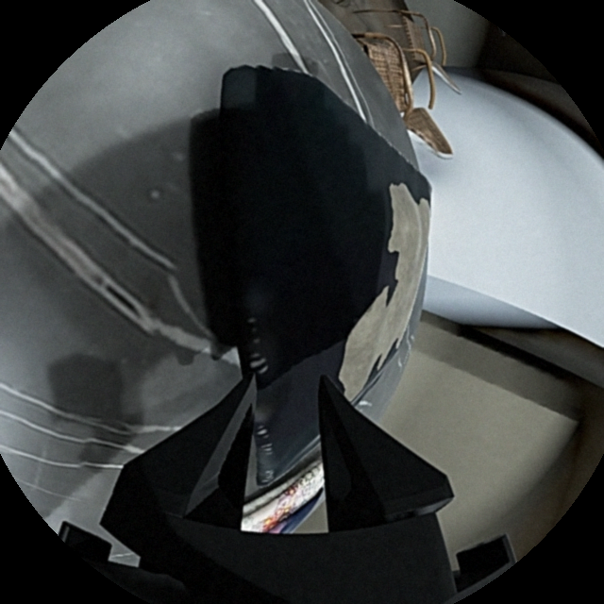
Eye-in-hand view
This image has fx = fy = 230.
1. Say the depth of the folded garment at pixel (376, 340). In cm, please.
15.9cm.
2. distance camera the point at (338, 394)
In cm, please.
8.4cm.
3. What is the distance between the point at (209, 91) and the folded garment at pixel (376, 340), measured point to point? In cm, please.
17.7cm.
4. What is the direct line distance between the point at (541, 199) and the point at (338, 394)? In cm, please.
152.9cm.
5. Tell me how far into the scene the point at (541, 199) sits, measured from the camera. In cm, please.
68.5cm.
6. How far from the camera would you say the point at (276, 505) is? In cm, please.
21.6cm.
